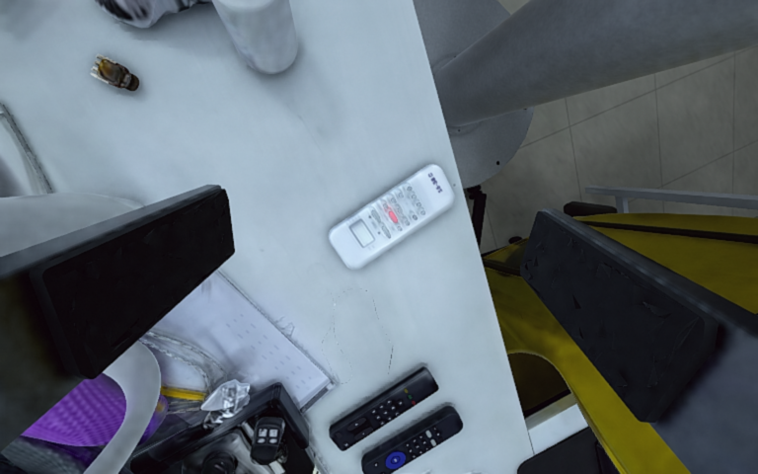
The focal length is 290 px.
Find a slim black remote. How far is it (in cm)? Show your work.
Position in the image: (416, 392)
Edges: (332, 441), (433, 376)
Span in pixels = sqrt((433 - 332)^2 + (441 - 376)^2) = 120 px
Real span: about 14.1 cm
Distance = focal length * real span / span in pixels = 290 * 14.1 / 120 = 34.1 cm
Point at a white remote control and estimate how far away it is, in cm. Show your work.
Position in the image: (357, 237)
Edges: (337, 253), (447, 181)
Span in pixels = sqrt((447 - 337)^2 + (253 - 181)^2) = 131 px
Real span: about 13.6 cm
Distance = focal length * real span / span in pixels = 290 * 13.6 / 131 = 30.1 cm
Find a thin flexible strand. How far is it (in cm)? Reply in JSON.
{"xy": [10, 121], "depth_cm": 22.1}
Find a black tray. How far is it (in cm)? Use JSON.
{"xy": [273, 397], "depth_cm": 30.0}
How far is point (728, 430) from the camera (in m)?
0.039
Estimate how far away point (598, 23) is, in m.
0.318
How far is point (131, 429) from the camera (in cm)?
12.4
